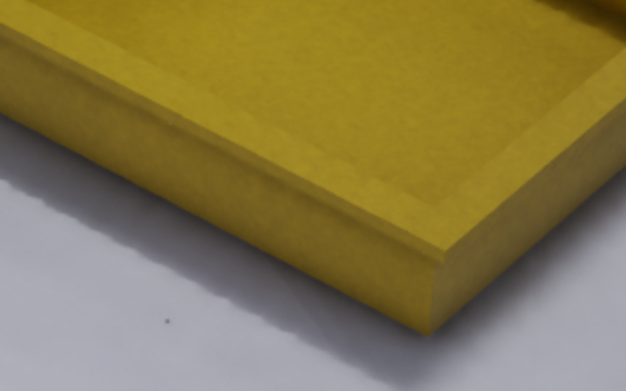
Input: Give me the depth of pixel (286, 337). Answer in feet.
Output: About 6.6 feet.
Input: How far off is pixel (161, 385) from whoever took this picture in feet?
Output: The depth is 6.5 feet.
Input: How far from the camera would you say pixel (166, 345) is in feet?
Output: Roughly 6.6 feet.
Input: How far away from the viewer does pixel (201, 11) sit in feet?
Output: Maybe 7.3 feet.
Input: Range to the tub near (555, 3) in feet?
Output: It's about 7.3 feet away.
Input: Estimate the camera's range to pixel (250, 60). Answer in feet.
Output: 7.2 feet.
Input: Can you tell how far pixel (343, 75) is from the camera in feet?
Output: Close to 7.1 feet.
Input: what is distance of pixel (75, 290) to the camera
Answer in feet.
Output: Maybe 6.7 feet.
